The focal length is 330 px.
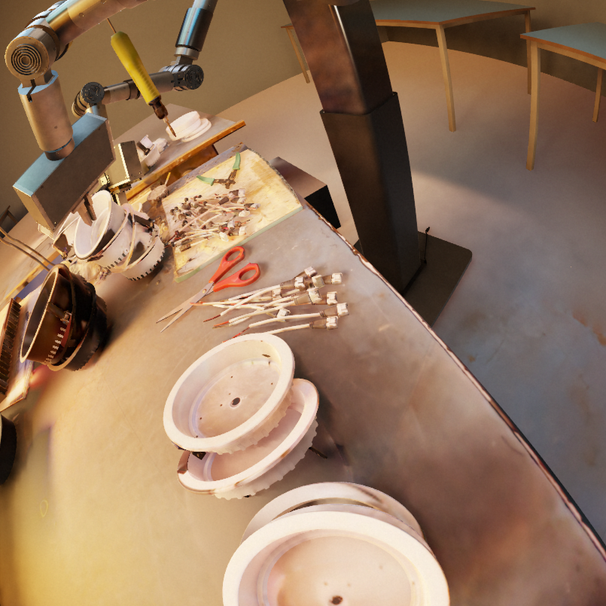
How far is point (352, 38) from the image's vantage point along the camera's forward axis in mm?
518

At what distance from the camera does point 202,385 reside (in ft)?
1.13

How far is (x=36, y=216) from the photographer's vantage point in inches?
12.57

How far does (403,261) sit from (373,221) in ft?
0.67

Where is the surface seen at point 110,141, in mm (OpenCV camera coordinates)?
(-275, -226, 368)

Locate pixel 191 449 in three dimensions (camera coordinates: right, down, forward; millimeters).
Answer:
(-92, 123, 243)

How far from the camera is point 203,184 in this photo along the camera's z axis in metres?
0.68

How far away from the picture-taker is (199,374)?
1.128 ft

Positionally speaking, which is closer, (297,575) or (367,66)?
(297,575)

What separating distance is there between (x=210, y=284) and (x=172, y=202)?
0.33 metres

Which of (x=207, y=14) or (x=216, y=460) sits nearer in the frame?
(x=216, y=460)

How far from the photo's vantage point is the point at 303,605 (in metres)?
0.16

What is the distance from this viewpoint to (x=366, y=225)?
1.00 m

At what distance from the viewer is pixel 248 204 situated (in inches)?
21.60

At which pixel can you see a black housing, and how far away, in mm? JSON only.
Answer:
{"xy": [52, 303], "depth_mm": 377}

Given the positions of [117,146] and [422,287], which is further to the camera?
[422,287]

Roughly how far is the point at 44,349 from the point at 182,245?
0.970ft

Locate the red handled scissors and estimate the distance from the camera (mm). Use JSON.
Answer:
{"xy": [236, 279], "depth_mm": 460}

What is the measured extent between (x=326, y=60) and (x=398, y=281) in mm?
778
